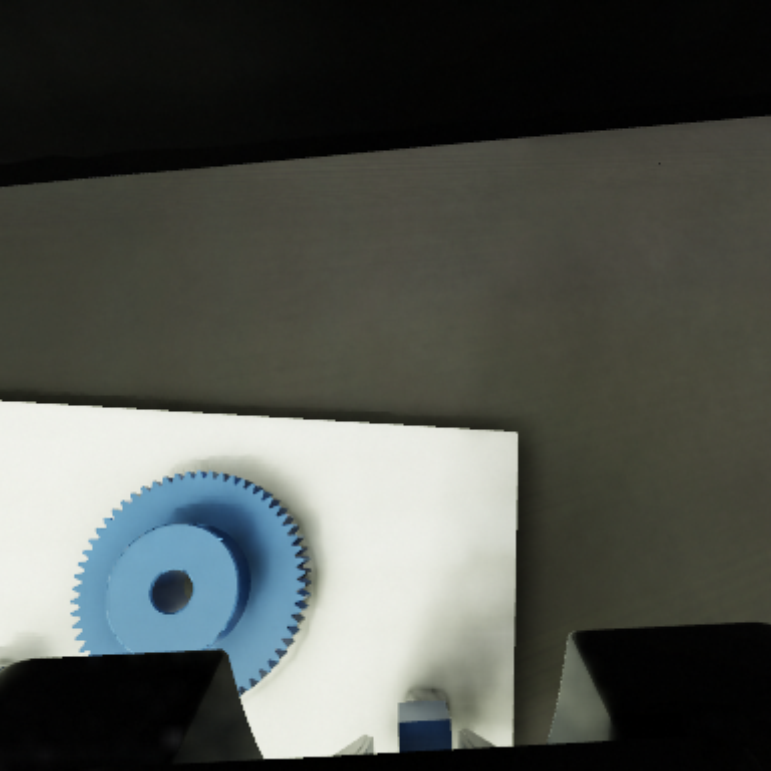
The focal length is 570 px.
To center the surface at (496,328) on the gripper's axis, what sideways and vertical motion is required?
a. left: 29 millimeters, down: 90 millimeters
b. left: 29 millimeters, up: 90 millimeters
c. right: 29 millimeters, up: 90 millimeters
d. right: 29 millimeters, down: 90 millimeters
c
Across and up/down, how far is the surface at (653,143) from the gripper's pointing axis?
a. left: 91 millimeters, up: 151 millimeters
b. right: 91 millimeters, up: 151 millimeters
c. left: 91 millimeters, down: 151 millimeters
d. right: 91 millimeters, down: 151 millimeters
b
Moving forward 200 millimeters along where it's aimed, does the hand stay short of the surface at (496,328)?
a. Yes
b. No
b
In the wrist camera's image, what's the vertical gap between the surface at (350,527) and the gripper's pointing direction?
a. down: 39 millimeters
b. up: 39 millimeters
b
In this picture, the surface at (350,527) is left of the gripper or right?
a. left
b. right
a
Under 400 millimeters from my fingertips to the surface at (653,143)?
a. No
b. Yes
b
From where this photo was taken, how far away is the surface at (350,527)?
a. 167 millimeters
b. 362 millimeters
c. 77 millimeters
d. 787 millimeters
a
